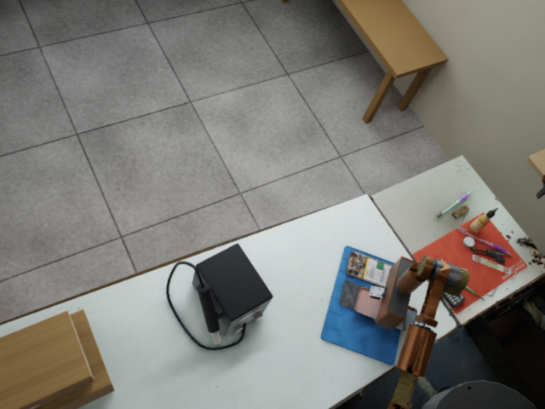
Of the red anti-slip mat near (482,280) and the hot air station near (248,298), which has the smaller depth? Use a full sentence. Answer: Measured from the camera, the closer of the red anti-slip mat near (482,280) and the hot air station near (248,298) is the hot air station.
How far does the blue work mat near (376,341) lie from the point of view of this shot? Use a full sentence. Answer: Looking through the camera, the blue work mat near (376,341) is about 1.37 m away.
Tell me how far into the scene the point at (350,308) sits, measured from the camera. Use a full sentence. Answer: The point at (350,308) lies at roughly 1.40 m from the camera.
Q: distance between the red anti-slip mat near (482,280) and the hot air station near (248,298)? Use a full sentence. Answer: distance from the red anti-slip mat near (482,280) to the hot air station near (248,298) is roughly 0.71 m
Along the viewing direction, how far away is the orange bottle near (473,227)? Use a full sentence. Answer: The z-distance from the camera to the orange bottle near (473,227) is 1.57 m.
How far away from the viewer does the point at (508,34) sit? Use a full sentence. Answer: The point at (508,34) sits 2.34 m from the camera.
